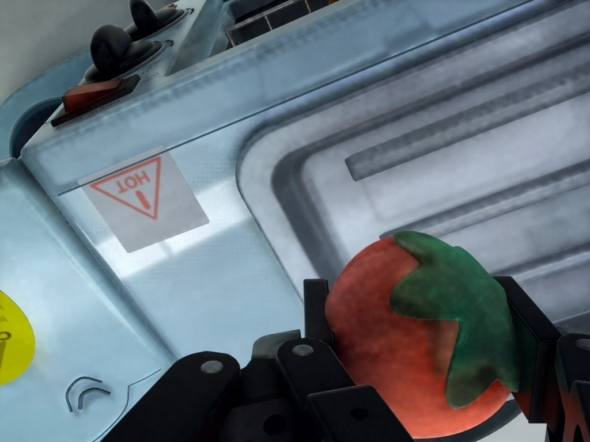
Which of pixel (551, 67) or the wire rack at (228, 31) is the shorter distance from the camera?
Pixel (551, 67) is closest.
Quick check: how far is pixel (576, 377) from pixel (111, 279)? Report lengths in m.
0.166 m
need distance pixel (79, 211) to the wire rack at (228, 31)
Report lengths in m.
0.122 m or so.
